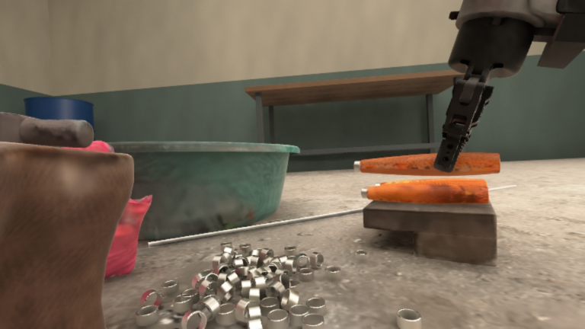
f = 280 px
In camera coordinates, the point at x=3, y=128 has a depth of 177 mm.
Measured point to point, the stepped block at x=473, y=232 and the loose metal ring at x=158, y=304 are 352 mm apart.
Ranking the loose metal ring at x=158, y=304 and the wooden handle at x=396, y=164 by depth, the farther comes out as the wooden handle.
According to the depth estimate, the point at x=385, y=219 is 380 mm from the camera.
